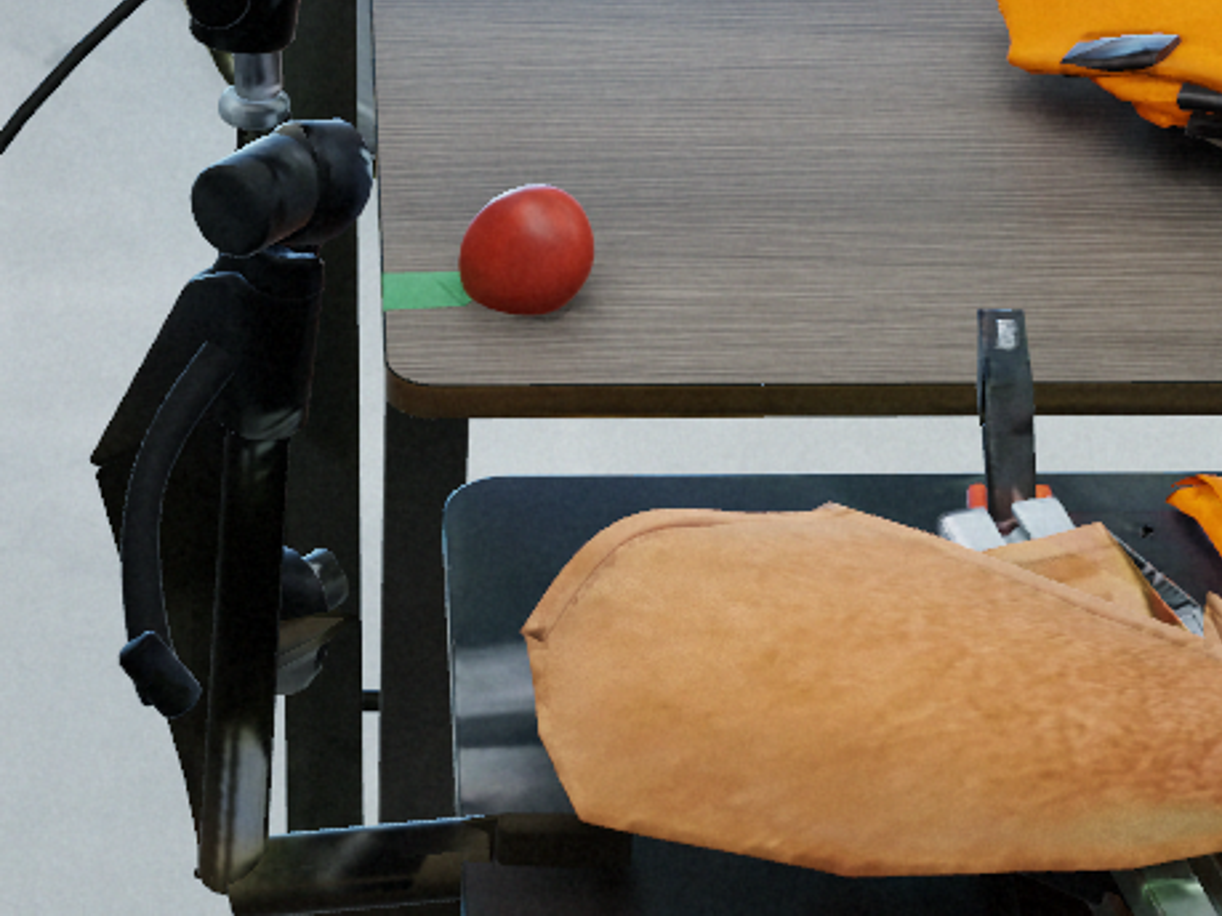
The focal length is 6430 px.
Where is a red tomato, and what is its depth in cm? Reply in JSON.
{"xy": [539, 248], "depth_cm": 220.9}
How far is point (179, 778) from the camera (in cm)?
315.3
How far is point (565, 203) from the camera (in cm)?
221.9
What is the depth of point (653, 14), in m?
2.41
